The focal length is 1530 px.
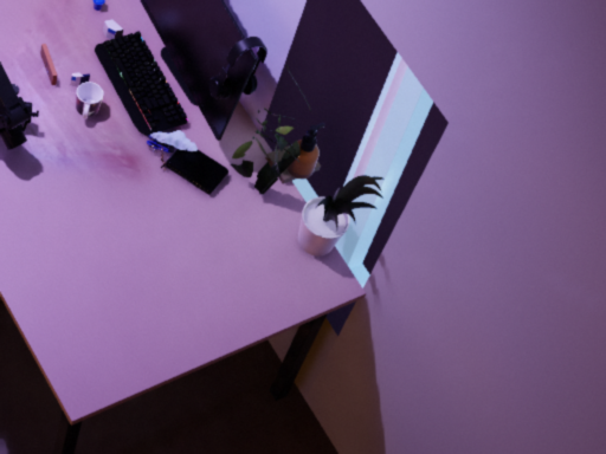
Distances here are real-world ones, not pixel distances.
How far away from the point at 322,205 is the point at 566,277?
3.396 ft

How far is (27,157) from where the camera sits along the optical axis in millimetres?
4420

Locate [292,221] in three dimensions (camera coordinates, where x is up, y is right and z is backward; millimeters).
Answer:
(16, -30, -4511)

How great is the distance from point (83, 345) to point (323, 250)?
2.489 feet

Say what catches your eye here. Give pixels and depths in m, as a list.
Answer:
- plant [316, 232]: 4.373 m
- black headphones [217, 91]: 4.323 m
- orange bottle [309, 154]: 4.496 m
- white crumpled tissue [181, 143]: 4.517 m
- black keyboard [135, 80]: 4.615 m

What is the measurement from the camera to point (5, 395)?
4.819 metres

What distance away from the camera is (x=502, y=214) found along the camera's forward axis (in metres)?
3.710

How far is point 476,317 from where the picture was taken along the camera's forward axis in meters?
3.973

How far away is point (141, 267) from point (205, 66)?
62.2 cm

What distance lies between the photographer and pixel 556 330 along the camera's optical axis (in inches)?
144.99

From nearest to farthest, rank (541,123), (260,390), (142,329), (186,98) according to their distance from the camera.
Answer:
1. (541,123)
2. (142,329)
3. (186,98)
4. (260,390)

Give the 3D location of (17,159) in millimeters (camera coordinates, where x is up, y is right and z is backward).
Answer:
(196, -823, -4410)

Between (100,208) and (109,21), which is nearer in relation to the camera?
(100,208)

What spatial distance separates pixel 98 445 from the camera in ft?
15.752

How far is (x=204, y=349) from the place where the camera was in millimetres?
4217

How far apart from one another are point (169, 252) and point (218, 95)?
0.468 meters

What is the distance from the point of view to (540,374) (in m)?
3.809

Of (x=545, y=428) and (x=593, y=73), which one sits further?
(x=545, y=428)
